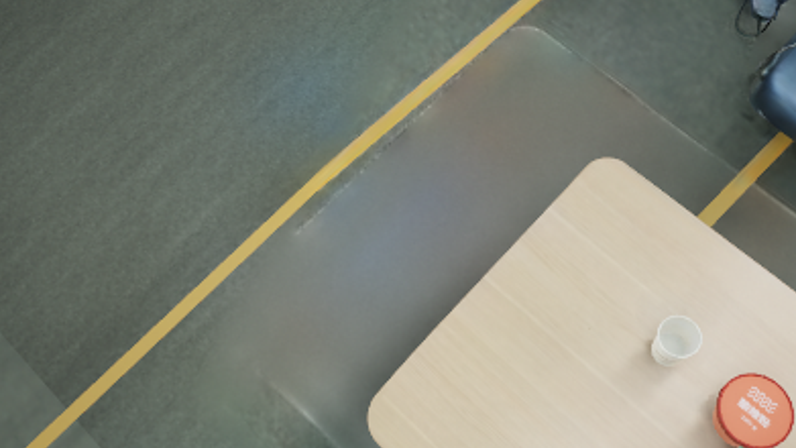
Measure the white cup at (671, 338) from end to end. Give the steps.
Actual size ≈ 7.6 cm
Edges: (659, 325), (689, 356)
Size in pixels = √((689 - 659)² + (356 - 325)²) = 43 px
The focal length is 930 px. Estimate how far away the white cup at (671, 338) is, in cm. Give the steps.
Distance = focal length × actual size / size in pixels = 930 × 7.6 / 43 = 164.4 cm
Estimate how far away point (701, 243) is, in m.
1.706
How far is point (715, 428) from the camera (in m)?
1.563
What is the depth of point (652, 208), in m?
1.739
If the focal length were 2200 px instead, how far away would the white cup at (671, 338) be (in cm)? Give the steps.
Distance = focal length × actual size / size in pixels = 2200 × 7.6 / 43 = 388.8 cm
